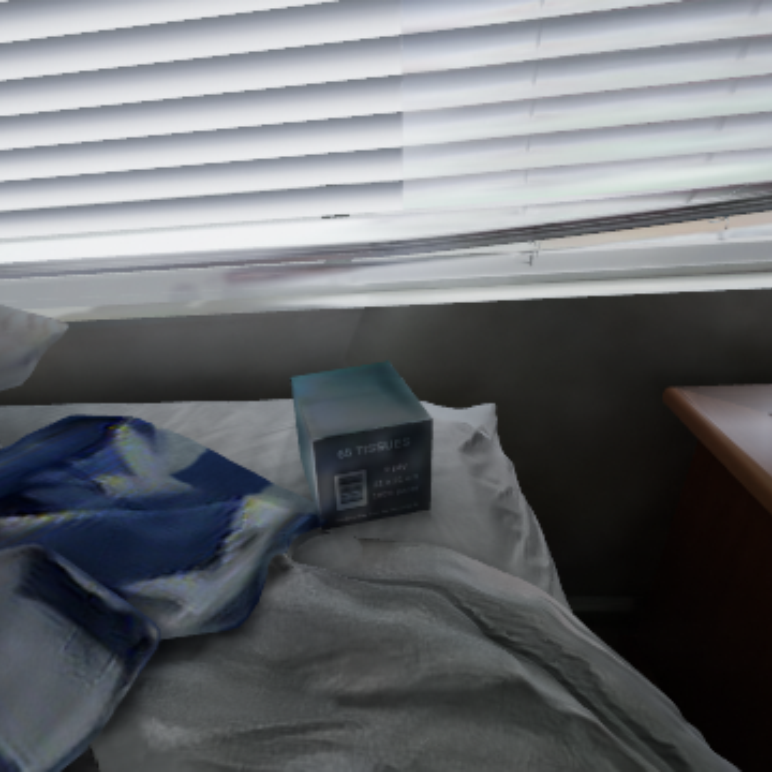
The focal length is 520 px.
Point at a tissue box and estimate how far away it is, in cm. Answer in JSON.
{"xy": [376, 442], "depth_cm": 47.5}
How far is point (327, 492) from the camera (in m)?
0.490
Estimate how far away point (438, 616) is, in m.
0.389
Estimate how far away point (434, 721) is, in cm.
33.3
